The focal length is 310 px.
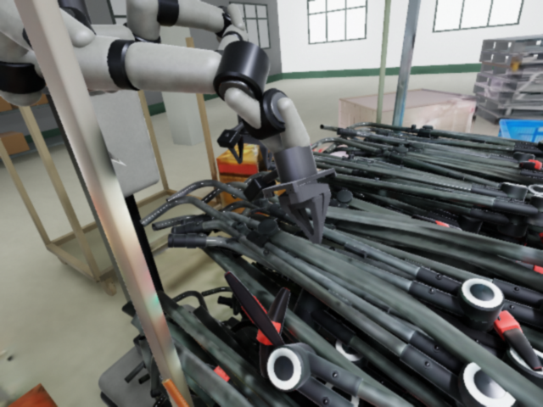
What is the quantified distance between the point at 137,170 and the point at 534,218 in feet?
3.085

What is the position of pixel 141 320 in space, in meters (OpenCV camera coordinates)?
(-0.188, 0.168, 0.453)

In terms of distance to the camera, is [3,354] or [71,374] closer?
[71,374]

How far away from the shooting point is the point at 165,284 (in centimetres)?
195.7

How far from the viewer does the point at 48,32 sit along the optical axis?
0.896ft

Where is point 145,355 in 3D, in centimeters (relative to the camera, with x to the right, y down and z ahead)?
(-31.4, 37.9, 78.4)

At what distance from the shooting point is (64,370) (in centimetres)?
146.9

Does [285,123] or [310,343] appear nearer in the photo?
[285,123]

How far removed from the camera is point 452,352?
367mm

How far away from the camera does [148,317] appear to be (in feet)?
1.411

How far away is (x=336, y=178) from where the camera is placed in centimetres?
89.1

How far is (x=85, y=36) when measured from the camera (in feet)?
1.314

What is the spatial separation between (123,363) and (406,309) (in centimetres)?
123.9

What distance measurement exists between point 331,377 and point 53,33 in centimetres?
46.3

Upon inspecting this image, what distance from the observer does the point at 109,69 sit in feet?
1.342

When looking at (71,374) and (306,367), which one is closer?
(306,367)

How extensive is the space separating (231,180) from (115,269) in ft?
4.204
